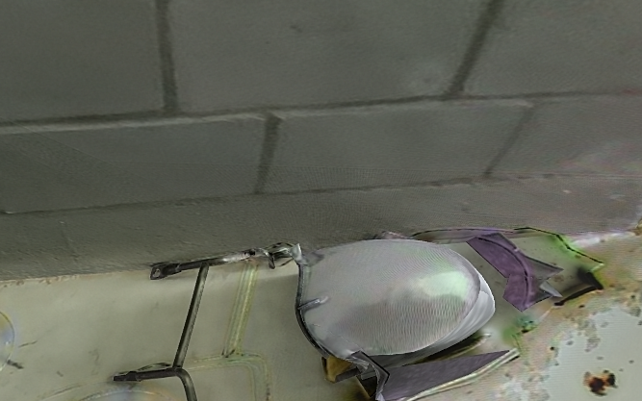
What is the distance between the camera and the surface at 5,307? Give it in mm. I'd estimate 1047 millimeters.
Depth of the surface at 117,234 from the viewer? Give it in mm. I'd say 1033 millimeters.
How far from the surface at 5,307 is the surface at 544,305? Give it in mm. Close to 1061 millimeters.
